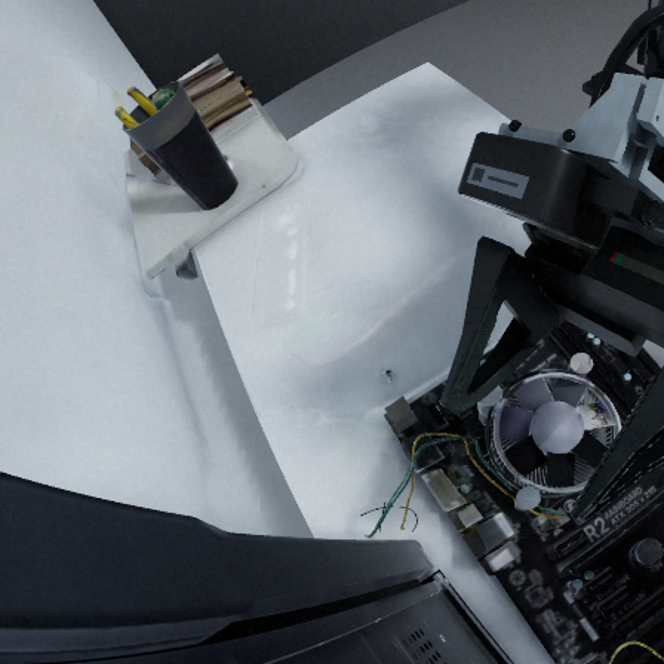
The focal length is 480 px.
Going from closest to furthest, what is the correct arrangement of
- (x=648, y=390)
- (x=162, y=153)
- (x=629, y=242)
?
(x=648, y=390) → (x=629, y=242) → (x=162, y=153)

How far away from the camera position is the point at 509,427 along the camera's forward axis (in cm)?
31.0

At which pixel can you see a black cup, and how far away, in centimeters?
(187,150), 50.6 centimeters

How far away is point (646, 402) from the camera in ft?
0.439

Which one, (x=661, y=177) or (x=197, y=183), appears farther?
(x=197, y=183)

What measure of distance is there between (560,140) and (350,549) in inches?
7.66

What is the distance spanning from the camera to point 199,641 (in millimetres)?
108

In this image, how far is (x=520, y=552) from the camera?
0.305 m

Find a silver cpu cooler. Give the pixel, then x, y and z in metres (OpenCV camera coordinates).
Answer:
[544, 420], at (0.141, 0.060, 0.292)

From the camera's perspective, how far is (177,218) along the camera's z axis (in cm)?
61.5

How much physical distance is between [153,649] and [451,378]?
0.548ft

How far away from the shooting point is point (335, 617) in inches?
6.20

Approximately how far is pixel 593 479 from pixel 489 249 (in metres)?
0.110

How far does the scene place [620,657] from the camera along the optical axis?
24.0 centimetres

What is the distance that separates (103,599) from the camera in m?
0.074

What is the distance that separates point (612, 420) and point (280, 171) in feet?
1.555

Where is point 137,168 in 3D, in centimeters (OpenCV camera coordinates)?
(-33.8, -27.1, 73.2)

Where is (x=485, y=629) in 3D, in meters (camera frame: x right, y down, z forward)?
(0.106, 0.224, 0.294)
